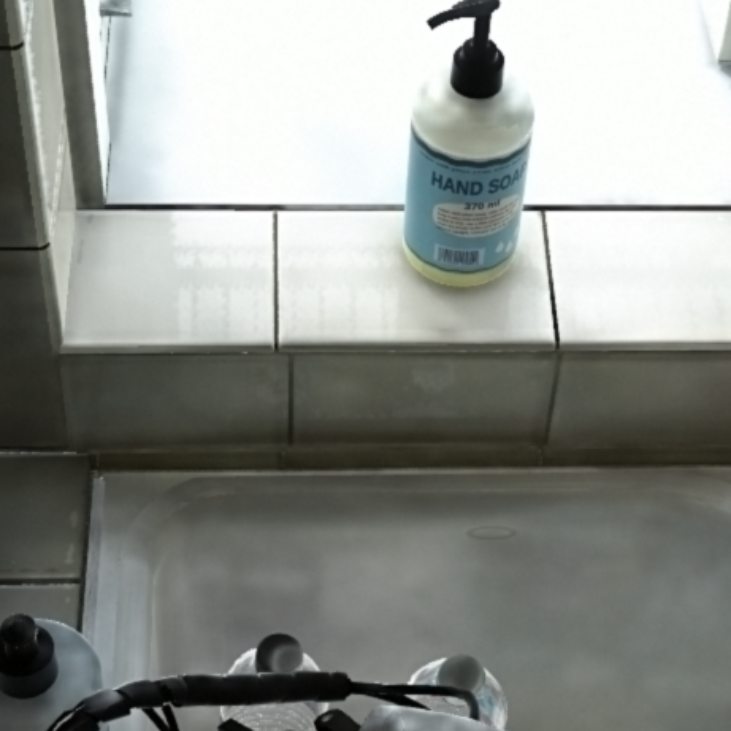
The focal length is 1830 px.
The blue soap pump bottle at (x=473, y=184) lies at roughly 99.0 cm from the camera.
The point at (x=183, y=167) is at a depth of 111.4 cm.
The depth of the point at (x=701, y=32) is 121.8 cm.
The z-distance from the camera to the point at (x=595, y=436) is 109.2 cm.
Looking through the camera, the point at (x=611, y=449) is about 109.8 cm away.
distance from the blue soap pump bottle at (x=473, y=184) to the point at (x=611, y=449) is roughly 20.4 cm
A string stretched from the point at (x=698, y=38) to the point at (x=278, y=348) would measure 39.0 cm.
